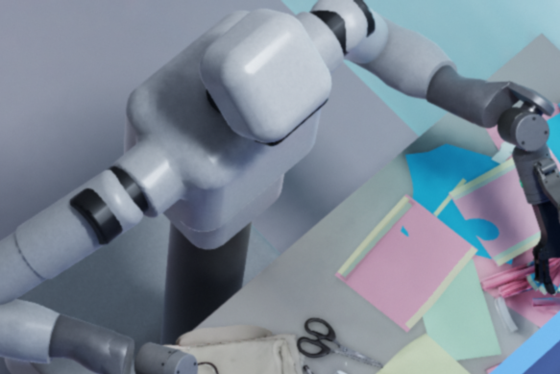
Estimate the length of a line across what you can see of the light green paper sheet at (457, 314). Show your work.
True size: about 10.9 cm
Endpoints: (424, 325), (486, 306)
Size in pixels = sqrt((486 - 424)^2 + (325 - 306)^2) = 65 px
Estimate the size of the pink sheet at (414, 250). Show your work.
True size: about 18.9 cm
Endpoints: (371, 304), (440, 220)
Size in pixels = sqrt((440 - 371)^2 + (304 - 220)^2) = 109 px
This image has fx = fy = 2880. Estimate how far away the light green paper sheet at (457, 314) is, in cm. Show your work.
Distance = focal length * true size / size in pixels = 2880 * 10.9 / 65 = 483.0 cm
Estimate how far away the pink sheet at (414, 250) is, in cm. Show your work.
Distance = focal length * true size / size in pixels = 2880 * 18.9 / 109 = 499.4 cm
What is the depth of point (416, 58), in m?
4.48
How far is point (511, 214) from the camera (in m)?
4.78
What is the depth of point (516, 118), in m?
4.39
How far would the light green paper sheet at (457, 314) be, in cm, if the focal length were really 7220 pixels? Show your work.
Distance = focal length * true size / size in pixels = 7220 * 10.9 / 65 = 1210.7 cm
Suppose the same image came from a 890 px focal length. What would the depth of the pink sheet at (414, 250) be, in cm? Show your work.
Distance = focal length * true size / size in pixels = 890 * 18.9 / 109 = 154.3 cm
